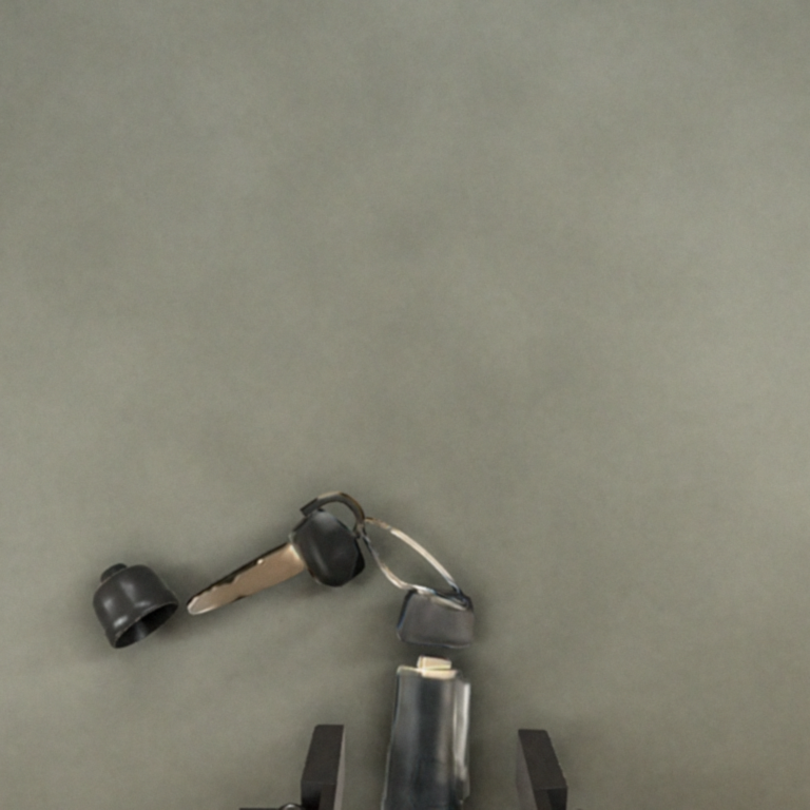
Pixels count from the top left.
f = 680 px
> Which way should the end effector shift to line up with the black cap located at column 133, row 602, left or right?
left
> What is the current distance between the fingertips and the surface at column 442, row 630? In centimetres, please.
3.1 cm
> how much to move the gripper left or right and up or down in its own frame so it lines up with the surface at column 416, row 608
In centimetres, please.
left by 0.4 cm, up by 3.4 cm
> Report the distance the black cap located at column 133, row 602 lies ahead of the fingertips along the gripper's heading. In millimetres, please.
13 mm
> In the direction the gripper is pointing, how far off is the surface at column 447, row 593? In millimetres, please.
21 mm
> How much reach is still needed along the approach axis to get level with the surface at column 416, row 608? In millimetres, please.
13 mm
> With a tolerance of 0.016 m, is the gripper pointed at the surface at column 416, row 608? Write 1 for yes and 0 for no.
0
